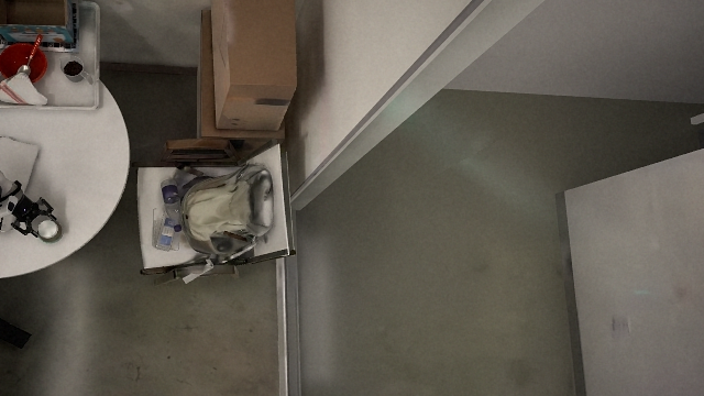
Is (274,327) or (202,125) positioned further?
(274,327)

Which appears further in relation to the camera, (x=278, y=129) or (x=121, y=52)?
(x=121, y=52)

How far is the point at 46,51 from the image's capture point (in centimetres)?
227.9

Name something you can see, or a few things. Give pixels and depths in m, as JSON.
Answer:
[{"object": "chair", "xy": [198, 146], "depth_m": 2.353}, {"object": "backpack", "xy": [240, 195], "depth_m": 2.309}, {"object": "carton", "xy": [248, 61], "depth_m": 1.894}]

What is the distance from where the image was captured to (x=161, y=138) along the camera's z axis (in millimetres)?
3083

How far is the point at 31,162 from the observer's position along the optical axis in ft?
7.18

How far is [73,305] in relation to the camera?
2836 millimetres

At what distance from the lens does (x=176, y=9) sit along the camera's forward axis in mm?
2488

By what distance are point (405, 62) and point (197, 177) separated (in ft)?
4.72

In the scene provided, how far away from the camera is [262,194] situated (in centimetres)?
227.8

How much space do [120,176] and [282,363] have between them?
51.26 inches

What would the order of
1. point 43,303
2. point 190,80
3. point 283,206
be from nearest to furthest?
point 283,206, point 43,303, point 190,80

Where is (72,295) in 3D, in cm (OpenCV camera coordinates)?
(-134.5, 46.8, 284.2)

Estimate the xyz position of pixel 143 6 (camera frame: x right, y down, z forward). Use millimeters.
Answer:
(-862, -794, 2446)

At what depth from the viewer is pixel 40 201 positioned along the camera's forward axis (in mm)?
2075

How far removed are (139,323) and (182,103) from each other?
45.36 inches

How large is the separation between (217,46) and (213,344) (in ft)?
4.97

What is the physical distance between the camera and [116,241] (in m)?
2.94
